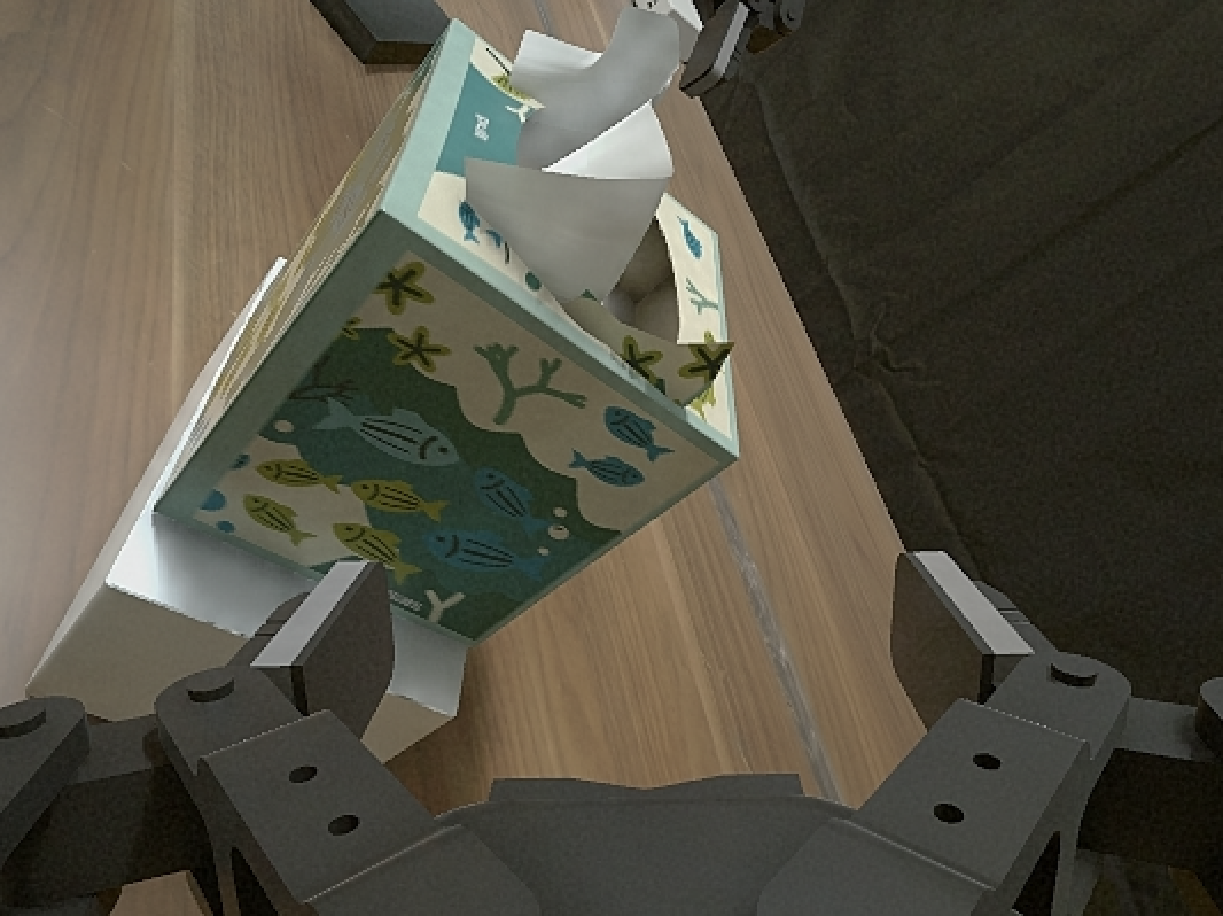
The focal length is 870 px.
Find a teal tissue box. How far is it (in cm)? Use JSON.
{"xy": [476, 416], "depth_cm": 23.1}
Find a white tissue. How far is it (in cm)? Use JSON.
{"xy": [586, 200], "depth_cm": 19.6}
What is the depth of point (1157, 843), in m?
0.099
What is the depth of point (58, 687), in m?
0.273
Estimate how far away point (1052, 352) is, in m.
0.744
